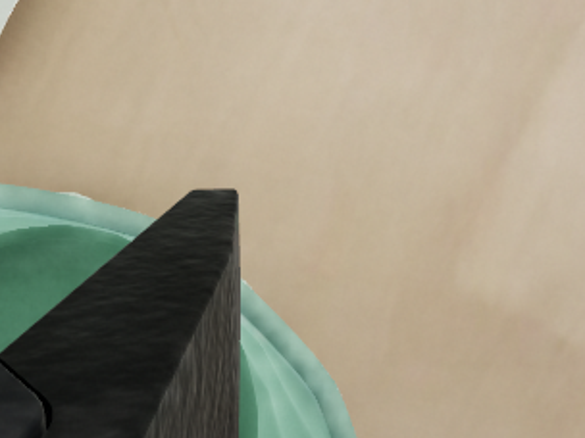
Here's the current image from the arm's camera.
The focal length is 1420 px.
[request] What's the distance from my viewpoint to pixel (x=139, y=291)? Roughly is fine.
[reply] 9 centimeters
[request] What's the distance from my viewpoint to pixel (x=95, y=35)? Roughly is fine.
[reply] 25 centimeters
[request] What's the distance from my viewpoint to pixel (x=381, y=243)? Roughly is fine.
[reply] 25 centimeters
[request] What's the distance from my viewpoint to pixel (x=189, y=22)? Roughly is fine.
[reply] 25 centimeters
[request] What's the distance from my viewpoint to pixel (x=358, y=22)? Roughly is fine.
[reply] 25 centimeters
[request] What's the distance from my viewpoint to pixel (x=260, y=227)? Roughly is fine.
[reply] 25 centimeters
